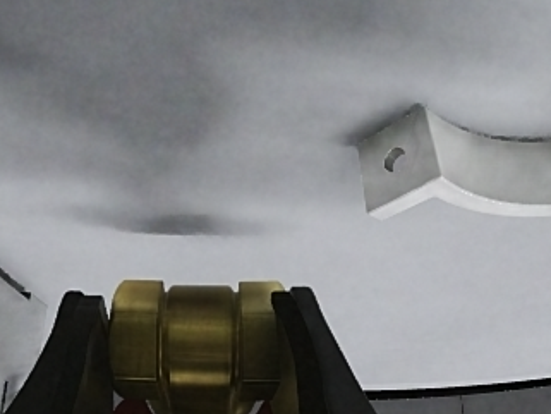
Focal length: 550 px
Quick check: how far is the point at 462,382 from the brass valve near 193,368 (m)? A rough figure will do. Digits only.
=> 0.41
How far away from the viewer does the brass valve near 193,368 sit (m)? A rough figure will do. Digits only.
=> 0.10
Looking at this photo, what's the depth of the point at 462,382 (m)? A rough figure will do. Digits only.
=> 0.44
